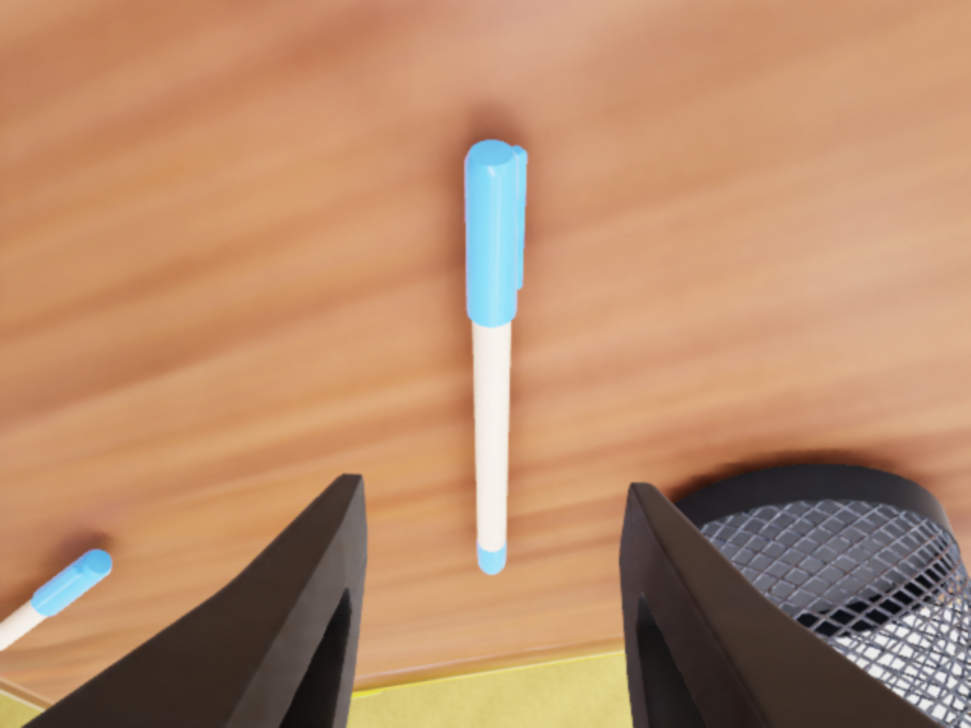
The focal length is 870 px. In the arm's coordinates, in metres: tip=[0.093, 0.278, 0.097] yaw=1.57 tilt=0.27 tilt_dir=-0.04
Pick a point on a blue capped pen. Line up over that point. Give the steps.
Blue capped pen: pixel (502, 164)
Going straight down, the gripper lands at: (502, 248)
Error right in the picture ≈ -0.001 m
Error up in the picture ≈ 0.017 m
Picture right, in the arm's axes = (cos(yaw), sin(yaw)) = (cos(1.57), sin(1.57)) = (0.001, 1.000)
Picture up, in the arm's axes = (-sin(yaw), cos(yaw)) = (-1.000, 0.001)
Move = error right * picture right + error up * picture up = -0.001 * (0.001, 1.000) + 0.017 * (-1.000, 0.001) = (-0.017, -0.001) m
Target = tip + move = (0.093, 0.278) + (-0.017, -0.001) = (0.076, 0.277) m
Length of the move = sqrt((-0.017)^2 + (-0.001)^2) = 0.017 m
Already lined up (within 0.02 m)? 0.017 < 0.02, so yes
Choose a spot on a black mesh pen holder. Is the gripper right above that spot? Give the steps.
Black mesh pen holder: pixel (848, 533)
Going straight down, the gripper lands at: (502, 248)
Error right in the picture ≈ 0.096 m
Error up in the picture ≈ -0.102 m
Picture right, in the arm's axes = (cos(yaw), sin(yaw)) = (cos(1.57), sin(1.57)) = (0.001, 1.000)
Picture up, in the arm's axes = (-sin(yaw), cos(yaw)) = (-1.000, 0.001)
Move = error right * picture right + error up * picture up = 0.096 * (0.001, 1.000) + (-0.102) * (-1.000, 0.001) = (0.102, 0.096) m
Target = tip + move = (0.093, 0.278) + (0.102, 0.096) = (0.195, 0.374) m
Length of the move = sqrt(0.102^2 + 0.096^2) = 0.140 m
Lined up (within 0.02 m)? 0.140 >= 0.02, so no
